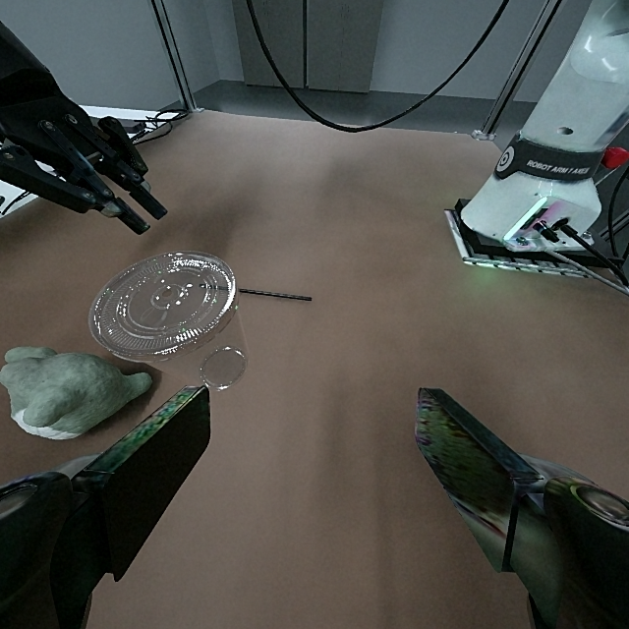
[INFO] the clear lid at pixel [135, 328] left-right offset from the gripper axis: Left 12.1 centimeters
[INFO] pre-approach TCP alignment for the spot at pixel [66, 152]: Left 23.3 centimeters / up 16.6 centimeters
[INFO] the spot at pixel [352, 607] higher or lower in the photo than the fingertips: Lower
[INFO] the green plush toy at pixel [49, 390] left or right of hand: Left
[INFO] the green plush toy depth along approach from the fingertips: 9.3 centimeters
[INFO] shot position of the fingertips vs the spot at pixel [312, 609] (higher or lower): Higher
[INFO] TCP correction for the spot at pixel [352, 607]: Right 2.9 centimeters / down 20.6 centimeters
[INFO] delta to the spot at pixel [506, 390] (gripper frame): Right 24.0 centimeters / down 8.8 centimeters / forward 18.1 centimeters
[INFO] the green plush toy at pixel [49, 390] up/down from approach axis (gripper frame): Down 4.3 centimeters
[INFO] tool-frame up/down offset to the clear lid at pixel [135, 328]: Up 1.6 centimeters
